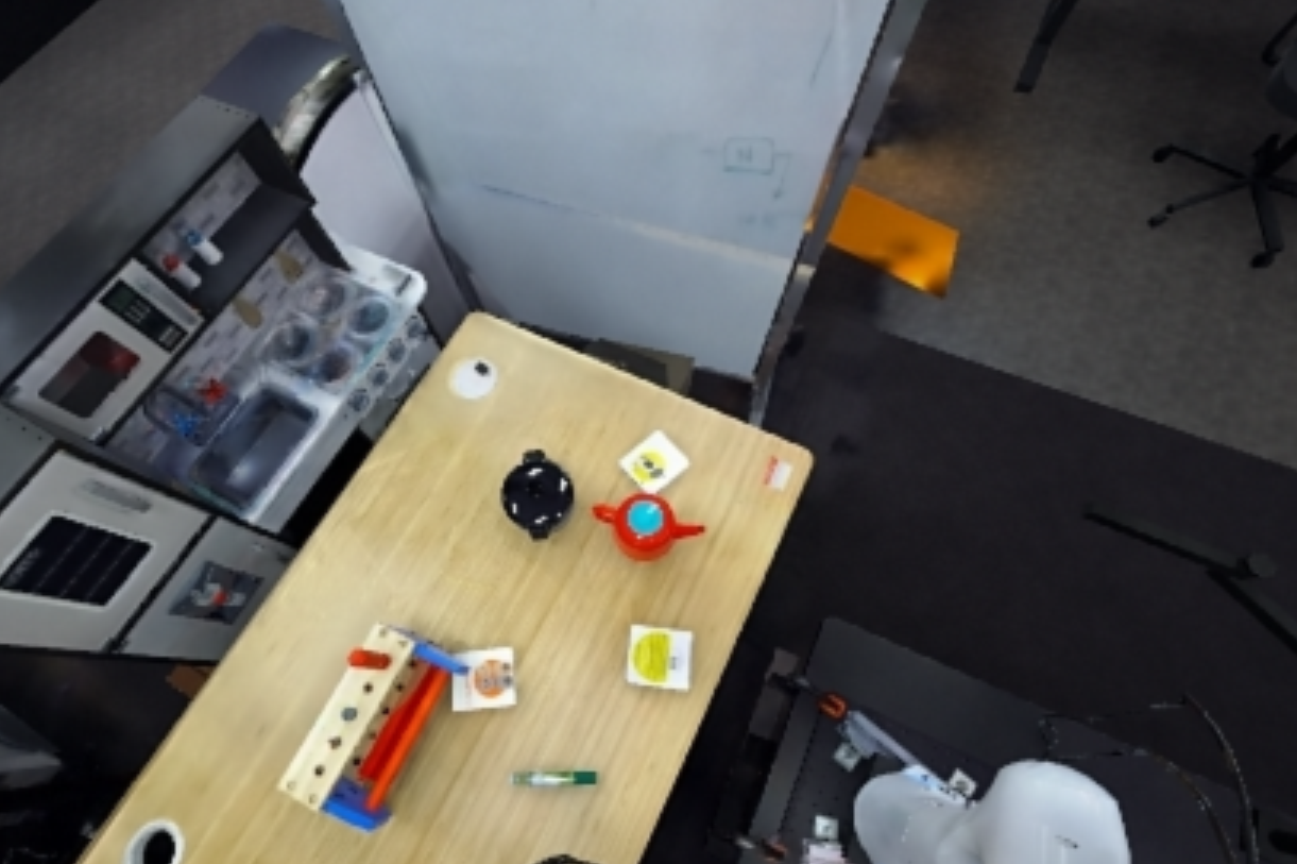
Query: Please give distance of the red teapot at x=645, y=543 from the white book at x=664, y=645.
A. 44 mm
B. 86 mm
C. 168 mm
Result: C.
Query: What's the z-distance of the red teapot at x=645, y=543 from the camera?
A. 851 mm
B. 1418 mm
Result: A.
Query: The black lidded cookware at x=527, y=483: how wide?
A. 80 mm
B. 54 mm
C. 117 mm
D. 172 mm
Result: C.
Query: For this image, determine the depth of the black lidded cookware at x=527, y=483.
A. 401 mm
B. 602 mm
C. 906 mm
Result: C.
